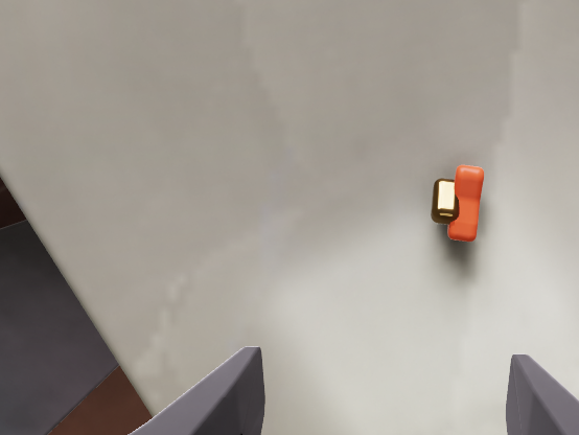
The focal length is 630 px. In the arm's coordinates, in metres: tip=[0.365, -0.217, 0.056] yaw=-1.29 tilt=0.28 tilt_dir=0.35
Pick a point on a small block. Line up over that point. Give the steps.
Small block: pixel (454, 205)
Where the gripper would land: (396, 249)
Offset right in the image ≈ 0.017 m
Offset up in the image ≈ 0.017 m
Image right, in the arm's axes = (cos(yaw), sin(yaw)) = (cos(-1.29), sin(-1.29)) = (0.277, -0.961)
Image up, in the arm's axes = (-sin(yaw), cos(yaw)) = (0.961, 0.277)
Move = offset right * image right + offset up * image up = 0.017 * (0.277, -0.961) + 0.017 * (0.961, 0.277) = (0.021, -0.012) m
Goal = tip + move = (0.365, -0.217) + (0.021, -0.012) = (0.386, -0.229) m
Length of the move = sqrt(0.021^2 + (-0.012)^2) = 0.024 m
Already lined up (within 0.02 m)? 0.024 >= 0.02, so no
